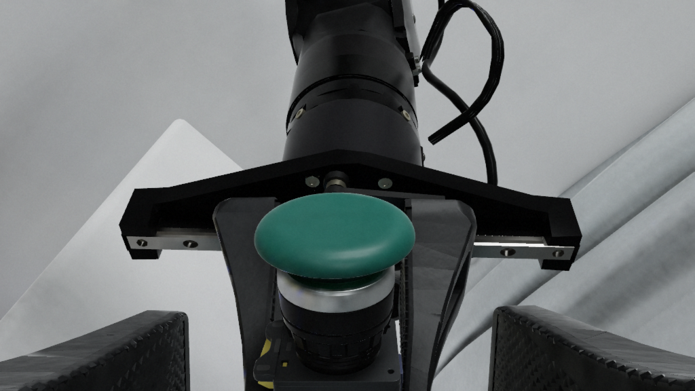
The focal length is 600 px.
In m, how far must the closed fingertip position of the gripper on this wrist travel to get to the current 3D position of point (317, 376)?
0.040

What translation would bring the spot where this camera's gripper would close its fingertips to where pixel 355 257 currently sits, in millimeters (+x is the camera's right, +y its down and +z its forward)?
(3, -18, 17)

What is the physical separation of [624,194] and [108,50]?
0.676 m

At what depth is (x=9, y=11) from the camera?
2.535 feet

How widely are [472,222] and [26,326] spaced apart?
1.234 ft

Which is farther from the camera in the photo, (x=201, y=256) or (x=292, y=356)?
(x=201, y=256)

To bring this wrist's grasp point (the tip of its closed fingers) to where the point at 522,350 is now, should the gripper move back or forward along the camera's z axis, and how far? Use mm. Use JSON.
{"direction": "back", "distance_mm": 18}

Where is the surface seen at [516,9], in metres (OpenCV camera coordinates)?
(0.211, -0.232, 0.749)

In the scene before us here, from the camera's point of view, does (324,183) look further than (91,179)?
No

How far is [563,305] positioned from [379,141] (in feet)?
1.664

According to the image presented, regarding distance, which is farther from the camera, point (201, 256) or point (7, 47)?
point (7, 47)

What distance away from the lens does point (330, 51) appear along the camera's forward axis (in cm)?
26.1

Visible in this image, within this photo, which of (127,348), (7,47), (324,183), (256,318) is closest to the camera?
(127,348)

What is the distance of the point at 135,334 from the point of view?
8.5 centimetres

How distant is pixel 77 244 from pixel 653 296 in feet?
1.912

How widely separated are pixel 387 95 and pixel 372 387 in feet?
0.425

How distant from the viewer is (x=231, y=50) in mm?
785

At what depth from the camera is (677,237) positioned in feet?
2.030

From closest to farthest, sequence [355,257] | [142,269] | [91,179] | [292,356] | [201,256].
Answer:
1. [355,257]
2. [292,356]
3. [142,269]
4. [201,256]
5. [91,179]

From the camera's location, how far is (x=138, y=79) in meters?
0.807

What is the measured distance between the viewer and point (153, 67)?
0.799m

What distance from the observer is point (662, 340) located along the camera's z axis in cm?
53.3

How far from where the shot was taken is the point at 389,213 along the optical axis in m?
0.142

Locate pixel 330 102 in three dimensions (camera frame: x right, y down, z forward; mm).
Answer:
(-6, -36, 234)

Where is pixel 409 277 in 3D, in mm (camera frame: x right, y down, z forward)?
(19, 25, 181)

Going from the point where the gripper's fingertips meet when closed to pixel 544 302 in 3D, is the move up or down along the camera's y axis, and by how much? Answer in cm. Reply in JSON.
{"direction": "down", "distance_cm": 9.2}

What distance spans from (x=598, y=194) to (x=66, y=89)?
2.339 feet
